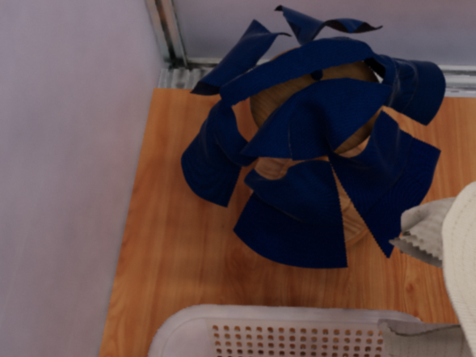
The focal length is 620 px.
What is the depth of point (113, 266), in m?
0.72
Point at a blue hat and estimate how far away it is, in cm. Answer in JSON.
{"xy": [301, 129], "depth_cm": 54.0}
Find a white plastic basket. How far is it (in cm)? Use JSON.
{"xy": [175, 352], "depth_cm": 58.5}
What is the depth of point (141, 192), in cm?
77.1
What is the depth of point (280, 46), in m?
0.91
